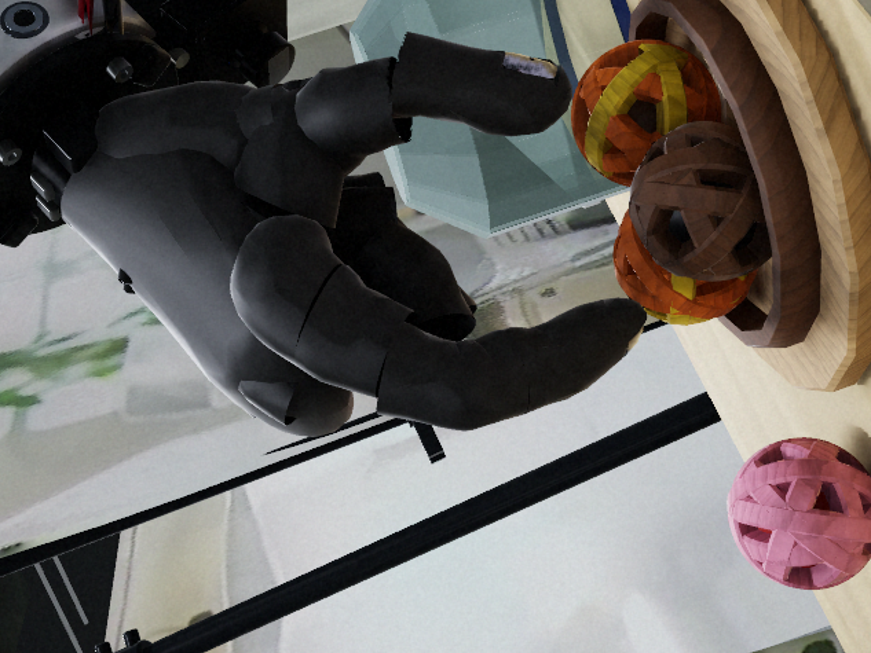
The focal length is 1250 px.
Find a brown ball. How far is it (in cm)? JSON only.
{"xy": [716, 198], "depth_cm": 30.8}
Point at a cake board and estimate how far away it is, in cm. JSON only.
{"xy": [816, 248], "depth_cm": 30.7}
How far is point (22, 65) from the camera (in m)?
0.343
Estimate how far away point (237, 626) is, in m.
0.858
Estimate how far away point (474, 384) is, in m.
0.301
